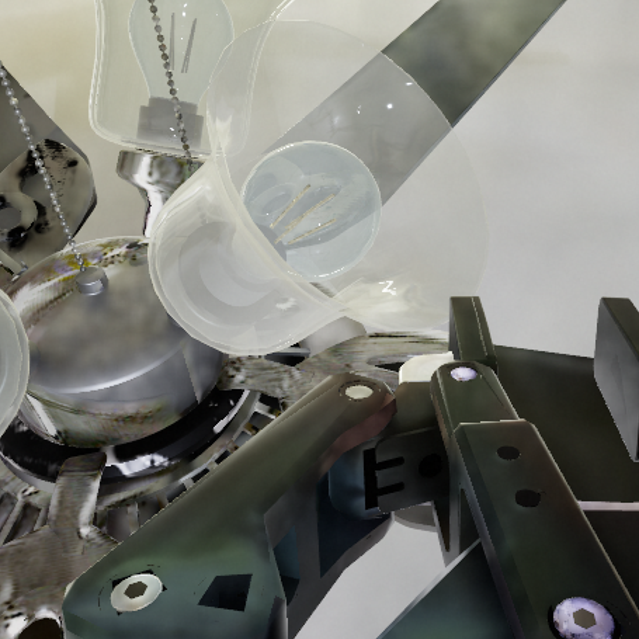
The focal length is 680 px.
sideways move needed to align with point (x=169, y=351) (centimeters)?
15.1 left
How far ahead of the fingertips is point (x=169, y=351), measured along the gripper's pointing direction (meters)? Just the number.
0.142
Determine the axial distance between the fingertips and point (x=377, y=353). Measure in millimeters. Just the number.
195
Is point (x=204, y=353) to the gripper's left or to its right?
left
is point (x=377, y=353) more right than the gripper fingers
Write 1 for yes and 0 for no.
0
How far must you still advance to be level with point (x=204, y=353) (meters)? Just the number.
0.167
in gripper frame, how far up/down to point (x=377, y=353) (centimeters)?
10.5 down
